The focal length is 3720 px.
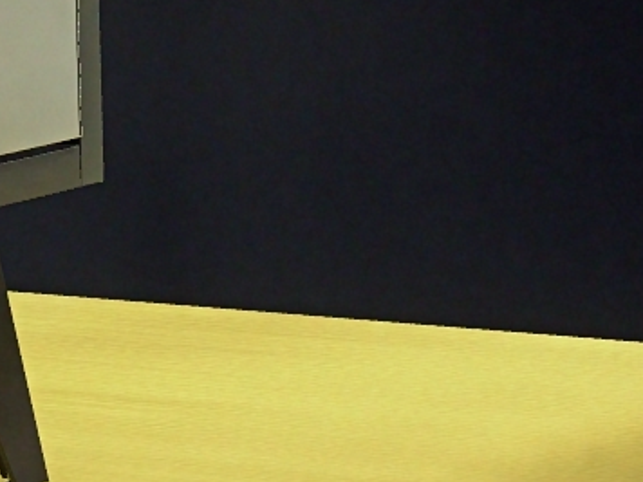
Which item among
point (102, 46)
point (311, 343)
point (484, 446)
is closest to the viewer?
point (484, 446)

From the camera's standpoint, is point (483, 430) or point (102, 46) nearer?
point (483, 430)

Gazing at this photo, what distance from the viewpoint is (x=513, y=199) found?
2.155m

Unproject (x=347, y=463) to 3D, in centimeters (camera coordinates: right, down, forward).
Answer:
(1.0, 8.7, 145.4)

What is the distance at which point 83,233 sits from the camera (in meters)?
2.263

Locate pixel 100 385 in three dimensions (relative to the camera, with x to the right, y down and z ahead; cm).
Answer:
(-9.6, 6.3, 161.7)

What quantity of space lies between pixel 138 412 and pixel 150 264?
0.692 meters

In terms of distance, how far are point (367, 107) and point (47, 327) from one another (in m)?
0.453

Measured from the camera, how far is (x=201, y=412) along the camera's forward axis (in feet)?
5.103

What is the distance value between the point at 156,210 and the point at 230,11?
5.30 inches

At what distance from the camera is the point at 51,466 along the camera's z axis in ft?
4.777

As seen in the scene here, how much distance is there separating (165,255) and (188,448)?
0.761m

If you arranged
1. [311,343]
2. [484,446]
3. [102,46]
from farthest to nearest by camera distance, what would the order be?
[102,46] > [311,343] > [484,446]

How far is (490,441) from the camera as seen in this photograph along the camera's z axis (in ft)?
4.886

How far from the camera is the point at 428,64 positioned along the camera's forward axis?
2.150 metres

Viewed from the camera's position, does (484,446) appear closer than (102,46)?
Yes

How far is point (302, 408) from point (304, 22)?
2.105 ft

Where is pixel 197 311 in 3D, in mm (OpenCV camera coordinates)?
(-60, 34, 1795)

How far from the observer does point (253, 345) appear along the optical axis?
5.590 ft

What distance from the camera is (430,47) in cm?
214.7

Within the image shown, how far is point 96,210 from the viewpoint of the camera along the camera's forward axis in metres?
2.255

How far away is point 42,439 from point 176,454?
0.064 metres

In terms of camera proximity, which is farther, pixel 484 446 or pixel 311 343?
pixel 311 343
